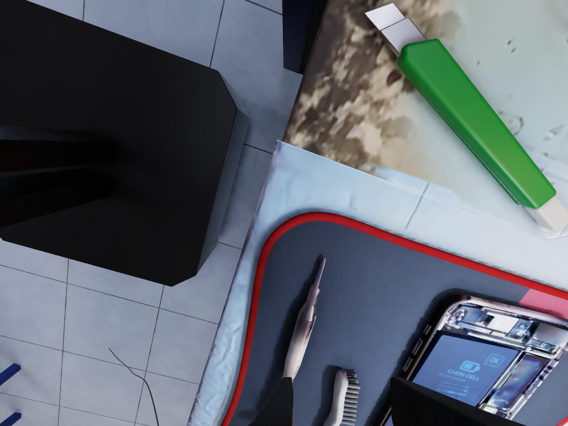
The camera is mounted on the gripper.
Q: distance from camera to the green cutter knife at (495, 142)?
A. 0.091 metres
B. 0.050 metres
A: A. 0.091 metres
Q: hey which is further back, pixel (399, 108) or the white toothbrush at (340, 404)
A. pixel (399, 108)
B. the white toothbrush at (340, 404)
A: B. the white toothbrush at (340, 404)
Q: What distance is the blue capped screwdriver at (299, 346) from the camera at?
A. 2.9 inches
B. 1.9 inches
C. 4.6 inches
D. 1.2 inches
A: C. 4.6 inches
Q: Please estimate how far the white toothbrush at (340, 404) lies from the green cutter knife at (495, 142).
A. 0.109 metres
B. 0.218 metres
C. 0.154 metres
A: C. 0.154 metres
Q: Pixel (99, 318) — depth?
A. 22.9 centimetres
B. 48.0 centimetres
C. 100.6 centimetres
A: C. 100.6 centimetres
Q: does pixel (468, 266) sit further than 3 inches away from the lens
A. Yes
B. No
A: A. Yes
